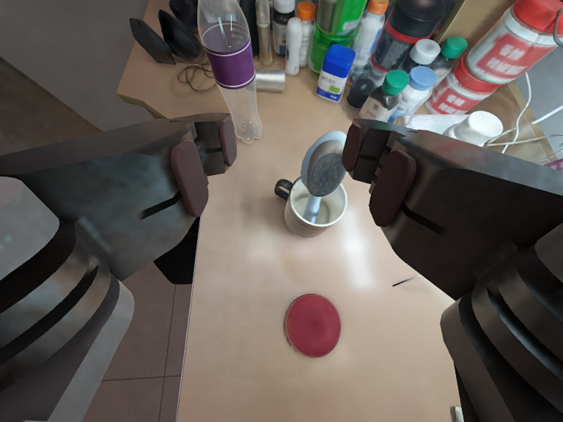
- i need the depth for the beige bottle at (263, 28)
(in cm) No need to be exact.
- Somewhere near 39 centimeters.
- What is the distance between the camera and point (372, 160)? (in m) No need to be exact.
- Roughly 0.10 meters.
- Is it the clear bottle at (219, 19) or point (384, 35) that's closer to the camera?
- The nearer one is the clear bottle at (219, 19).
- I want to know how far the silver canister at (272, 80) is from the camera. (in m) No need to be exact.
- About 0.41 meters.
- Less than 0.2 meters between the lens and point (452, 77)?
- No
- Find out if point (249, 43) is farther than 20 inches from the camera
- No
